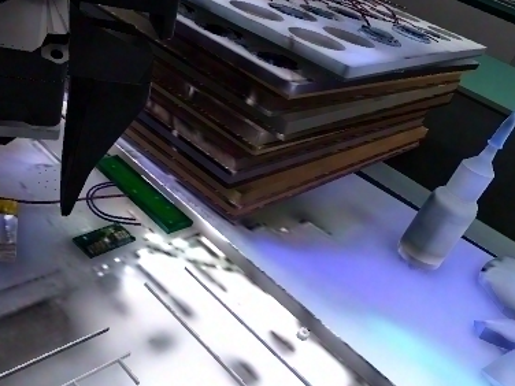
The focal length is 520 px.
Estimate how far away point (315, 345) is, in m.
0.22
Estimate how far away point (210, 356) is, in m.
0.20
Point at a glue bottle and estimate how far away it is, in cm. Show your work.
Position in the image: (449, 216)
Endpoints: (412, 265), (458, 197)
Size in the image = √((458 - 412)² + (265 - 197)²) = 82 px
True size ≈ 5.0 cm
Distance from the camera = focal length × true size / size in the image = 520 × 5.0 / 82 = 31.7 cm
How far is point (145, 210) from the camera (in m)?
0.26
